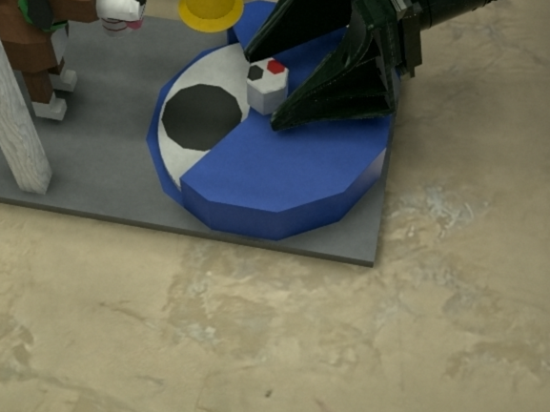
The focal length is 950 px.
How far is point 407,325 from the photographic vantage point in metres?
0.63

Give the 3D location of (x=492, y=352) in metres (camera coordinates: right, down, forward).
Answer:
(0.141, 0.095, 0.619)

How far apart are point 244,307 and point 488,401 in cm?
16.8

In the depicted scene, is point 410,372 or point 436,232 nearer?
point 410,372

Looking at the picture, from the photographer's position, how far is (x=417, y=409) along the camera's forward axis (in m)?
0.60

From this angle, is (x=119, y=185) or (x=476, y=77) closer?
(x=119, y=185)

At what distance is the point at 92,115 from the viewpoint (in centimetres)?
69.0

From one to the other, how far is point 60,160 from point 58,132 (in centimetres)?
2.4

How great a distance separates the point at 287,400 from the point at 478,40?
12.74 inches

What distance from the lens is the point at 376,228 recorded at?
649 millimetres

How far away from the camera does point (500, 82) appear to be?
0.72 m

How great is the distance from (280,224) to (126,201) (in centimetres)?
11.3

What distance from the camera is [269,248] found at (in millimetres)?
649

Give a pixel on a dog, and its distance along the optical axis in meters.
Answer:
(42, 4), 0.563 meters

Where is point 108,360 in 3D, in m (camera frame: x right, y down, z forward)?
(-0.108, 0.100, 0.614)

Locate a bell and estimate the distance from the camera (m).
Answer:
[220, 12], 0.557 m

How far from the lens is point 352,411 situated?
1.967 ft

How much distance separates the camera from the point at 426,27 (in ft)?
1.93

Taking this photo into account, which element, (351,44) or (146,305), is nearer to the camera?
(351,44)
